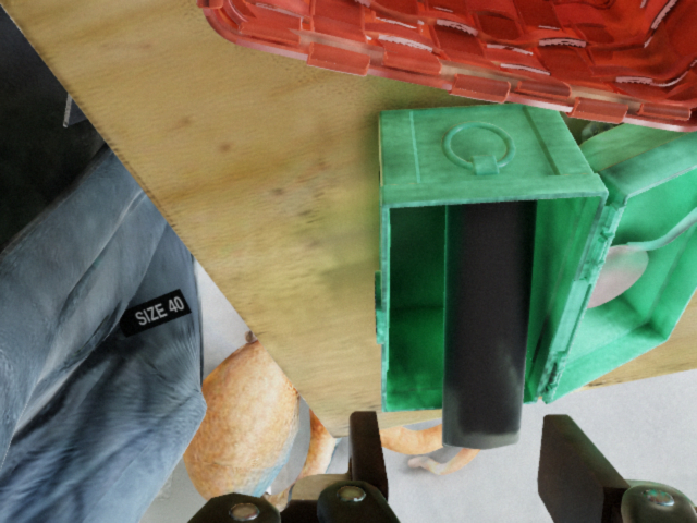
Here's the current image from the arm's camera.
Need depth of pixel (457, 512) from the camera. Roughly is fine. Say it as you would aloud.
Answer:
one hundred thirteen centimetres
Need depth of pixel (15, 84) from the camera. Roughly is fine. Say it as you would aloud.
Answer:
fifty-eight centimetres
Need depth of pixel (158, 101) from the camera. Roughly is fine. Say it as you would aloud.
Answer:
twenty-six centimetres
